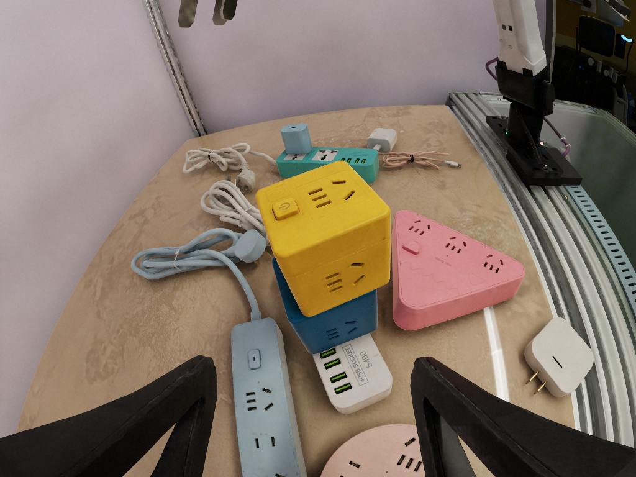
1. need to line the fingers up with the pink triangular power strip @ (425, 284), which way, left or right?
Right.
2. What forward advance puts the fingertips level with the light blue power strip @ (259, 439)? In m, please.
0.04 m.
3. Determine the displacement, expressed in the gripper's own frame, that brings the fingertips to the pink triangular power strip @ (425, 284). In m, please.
Right: 0.09 m / down: 0.03 m / forward: 0.12 m.
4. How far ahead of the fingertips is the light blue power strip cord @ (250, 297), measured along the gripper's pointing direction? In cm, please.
17 cm.
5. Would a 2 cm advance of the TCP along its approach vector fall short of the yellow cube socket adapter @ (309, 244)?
Yep.
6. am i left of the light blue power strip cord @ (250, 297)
Nope.
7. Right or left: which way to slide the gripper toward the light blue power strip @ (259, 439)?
Left.
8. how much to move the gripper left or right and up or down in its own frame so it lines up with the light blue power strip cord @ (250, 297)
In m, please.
Left: 0.07 m / down: 0.07 m.
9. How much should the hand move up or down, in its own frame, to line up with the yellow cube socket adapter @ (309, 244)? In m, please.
Up: 0.03 m.
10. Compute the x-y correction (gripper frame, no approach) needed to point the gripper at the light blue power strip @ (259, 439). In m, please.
Left: 0.04 m / down: 0.12 m.
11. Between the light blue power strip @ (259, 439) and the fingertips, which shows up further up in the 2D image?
The fingertips.
